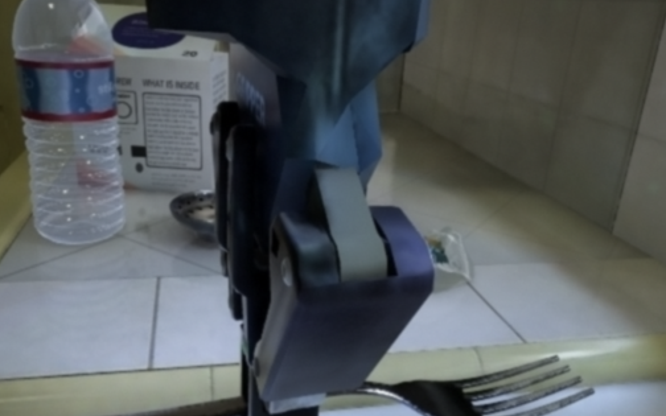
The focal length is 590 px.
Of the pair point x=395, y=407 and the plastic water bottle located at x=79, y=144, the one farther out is the plastic water bottle located at x=79, y=144.
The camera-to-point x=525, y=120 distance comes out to 27.0 inches.
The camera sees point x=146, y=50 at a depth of 21.3 inches.
